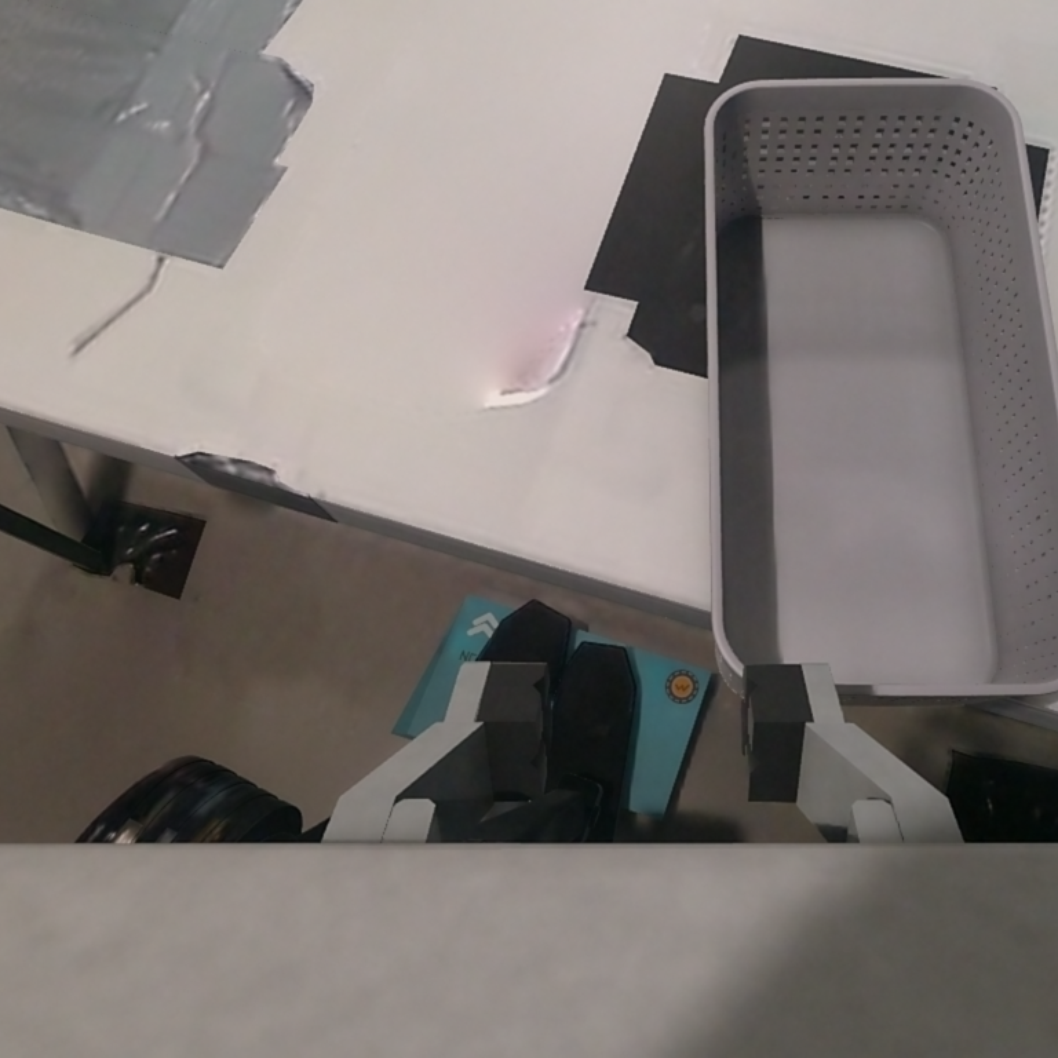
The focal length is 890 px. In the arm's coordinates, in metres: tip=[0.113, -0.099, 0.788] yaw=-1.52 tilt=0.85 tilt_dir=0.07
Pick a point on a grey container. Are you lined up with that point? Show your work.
Grey container: at (825, 506)
Spot straight below the gripper: (667, 800)
Offset right in the picture: about 0.050 m
Offset up in the picture: about 0.067 m
Picture right, in the arm's axes = (cos(yaw), sin(yaw)) = (cos(-1.52), sin(-1.52)) = (0.051, -0.999)
Picture up, in the arm's axes = (-sin(yaw), cos(yaw)) = (0.999, 0.051)
Move = offset right * picture right + offset up * picture up = 0.050 * (0.051, -0.999) + 0.067 * (0.999, 0.051) = (0.069, -0.047) m
Target = tip + move = (0.113, -0.099) + (0.069, -0.047) = (0.182, -0.146) m
Distance to move = sqrt(0.069^2 + (-0.047)^2) = 0.083 m
Lined up (within 0.02 m)? 0.083 >= 0.02, so no
